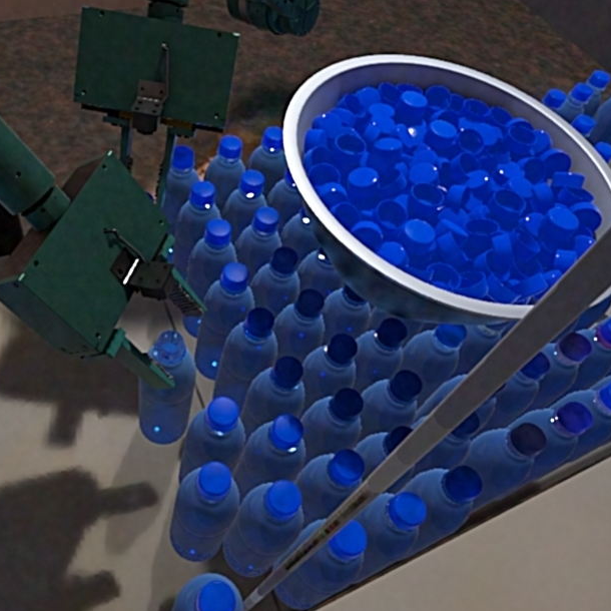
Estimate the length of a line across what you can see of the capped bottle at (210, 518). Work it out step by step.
Physical size ≈ 5.8 cm
Edges: (173, 508), (231, 525)
Size in pixels = √((231 - 173)² + (525 - 508)²) = 60 px
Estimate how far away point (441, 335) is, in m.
0.591
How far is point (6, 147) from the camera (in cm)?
40.7
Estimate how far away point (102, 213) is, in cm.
46.8
